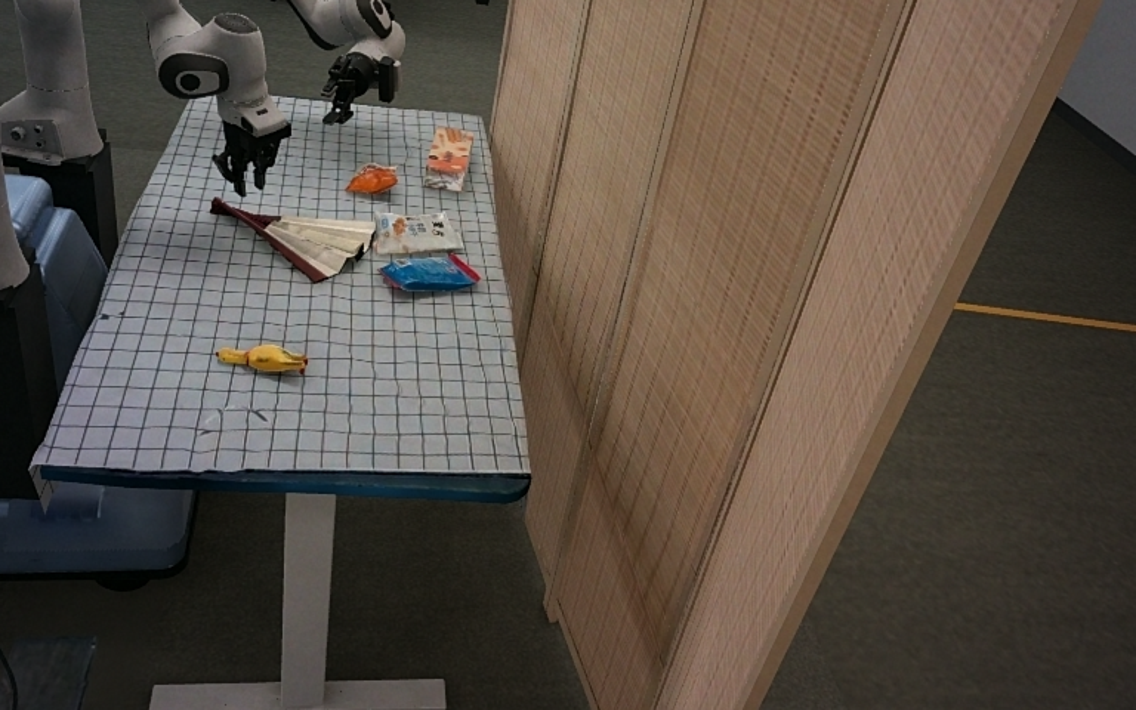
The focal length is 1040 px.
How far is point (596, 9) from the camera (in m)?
1.97
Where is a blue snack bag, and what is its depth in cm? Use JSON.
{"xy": [403, 271], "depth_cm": 193.7}
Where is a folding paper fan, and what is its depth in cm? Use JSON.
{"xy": [329, 246], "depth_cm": 199.6}
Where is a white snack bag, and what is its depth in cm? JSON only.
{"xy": [431, 235], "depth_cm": 208.1}
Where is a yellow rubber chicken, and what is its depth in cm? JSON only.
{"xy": [268, 354], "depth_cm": 166.6}
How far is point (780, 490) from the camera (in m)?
1.21
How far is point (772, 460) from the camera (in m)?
1.29
